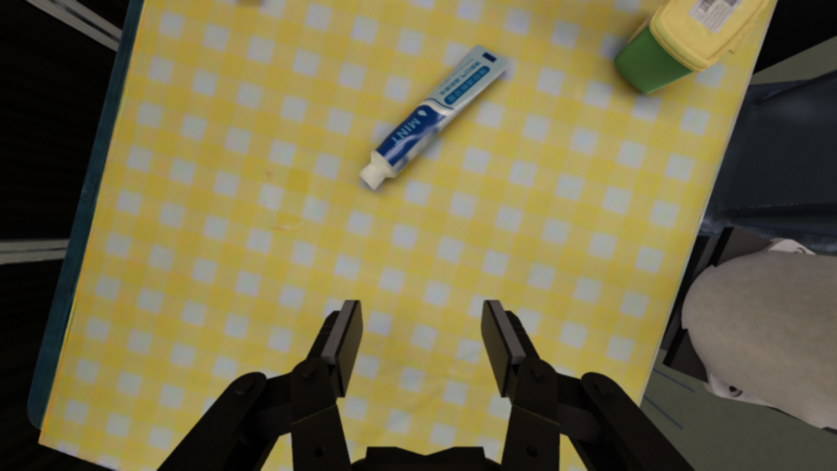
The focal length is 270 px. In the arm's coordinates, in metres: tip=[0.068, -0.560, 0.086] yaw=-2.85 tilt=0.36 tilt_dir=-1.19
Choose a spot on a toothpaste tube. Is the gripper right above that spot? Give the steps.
Toothpaste tube: pixel (442, 106)
Spot straight below the gripper: (425, 264)
Offset right in the picture ≈ 0.019 m
Offset up in the picture ≈ 0.170 m
Picture right, in the arm's axes = (cos(yaw), sin(yaw)) = (cos(-2.85), sin(-2.85)) = (-0.958, -0.287)
Picture up, in the arm's axes = (-sin(yaw), cos(yaw)) = (0.287, -0.958)
Move = offset right × picture right + offset up × picture up = 0.019 × (-0.958, -0.287) + 0.170 × (0.287, -0.958) = (0.031, -0.168) m
Goal = tip + move = (0.068, -0.560) + (0.031, -0.168) = (0.099, -0.728) m
Distance to move = √(0.031² + (-0.168)²) = 0.171 m
Lined up (within 0.02 m)? 0.171 ≥ 0.02, so no
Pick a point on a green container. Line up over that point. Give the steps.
Green container: pixel (696, 46)
Spot straight below the gripper: (425, 264)
Offset right in the picture ≈ 0.237 m
Offset up in the picture ≈ 0.200 m
Picture right, in the arm's axes = (cos(yaw), sin(yaw)) = (cos(-2.85), sin(-2.85)) = (-0.958, -0.287)
Picture up, in the arm's axes = (-sin(yaw), cos(yaw)) = (0.287, -0.958)
Move = offset right × picture right + offset up × picture up = 0.237 × (-0.958, -0.287) + 0.200 × (0.287, -0.958) = (-0.170, -0.260) m
Goal = tip + move = (0.068, -0.560) + (-0.170, -0.260) = (-0.102, -0.820) m
Distance to move = √((-0.170)² + (-0.260)²) = 0.311 m
Lined up already (within 0.02 m)? 0.311 ≥ 0.02, so no
